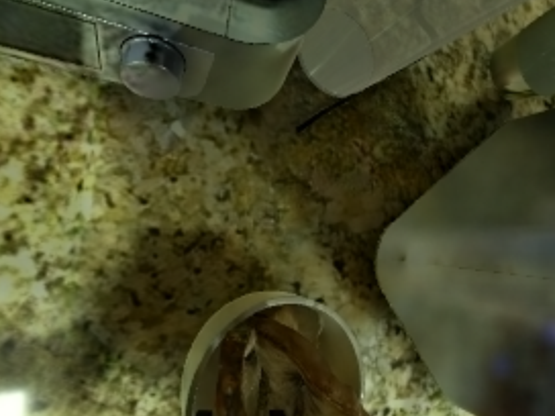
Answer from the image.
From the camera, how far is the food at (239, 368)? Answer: 4.9 inches from the camera.
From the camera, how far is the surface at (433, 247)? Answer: 8.4 inches from the camera.
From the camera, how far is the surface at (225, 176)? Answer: 8.7 inches from the camera.
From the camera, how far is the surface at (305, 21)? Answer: 6.5 inches from the camera.
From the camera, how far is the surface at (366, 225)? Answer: 10.8 inches from the camera.
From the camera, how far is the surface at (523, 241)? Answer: 6.7 inches from the camera.
